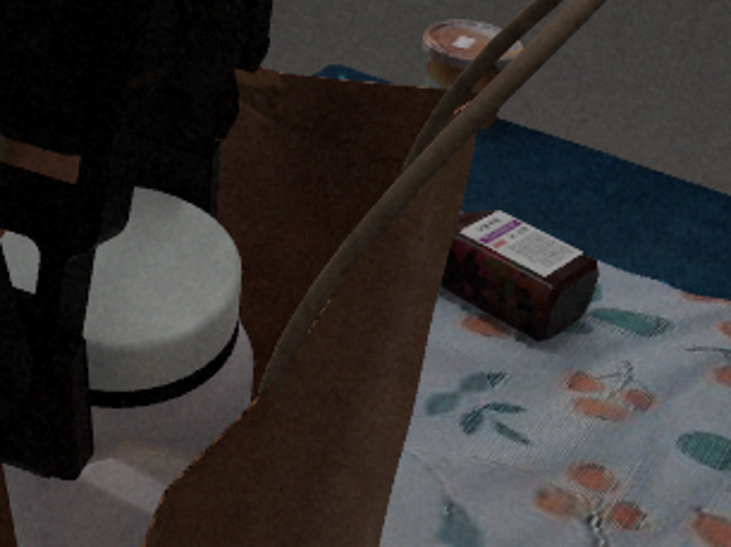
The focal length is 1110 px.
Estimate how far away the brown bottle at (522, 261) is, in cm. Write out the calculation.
Actual size ~ 6.2 cm
Edge pixels: (494, 318), (539, 229)
Apparent size = sqrt((539 - 494)**2 + (318 - 229)**2) = 100 px
Depth = focal length * actual size / apparent size = 1110 * 6.2 / 100 = 68.8 cm
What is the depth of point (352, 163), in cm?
32.1
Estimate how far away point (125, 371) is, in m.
0.22
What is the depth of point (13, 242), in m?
0.23
